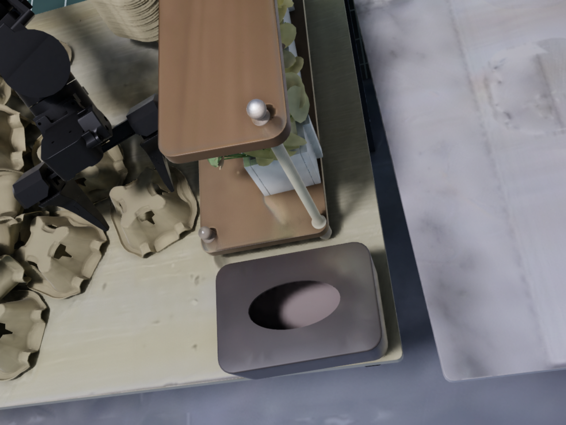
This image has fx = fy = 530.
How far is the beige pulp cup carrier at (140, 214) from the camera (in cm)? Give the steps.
Real size ≈ 11.0 cm
Edges: (114, 227), (191, 191)
Size in pixels = √((191 − 114)² + (227 − 191)²) = 85 px
Distance = focal length × real size / size in pixels = 530 × 11.0 / 85 = 68.6 cm
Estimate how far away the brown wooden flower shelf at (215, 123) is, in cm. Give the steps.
Real size ≈ 10.3 cm
Edges: (157, 132), (289, 112)
Size in pixels = √((289 − 157)² + (132 − 112)²) = 134 px
Distance = focal length × real size / size in pixels = 530 × 10.3 / 134 = 40.7 cm
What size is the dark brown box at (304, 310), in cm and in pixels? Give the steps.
Real size ≈ 16.1 cm
Edges: (216, 324), (381, 298)
Size in pixels = √((381 − 216)² + (324 − 298)²) = 167 px
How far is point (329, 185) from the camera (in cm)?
62.2
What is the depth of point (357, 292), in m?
0.49
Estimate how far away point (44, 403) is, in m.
0.62
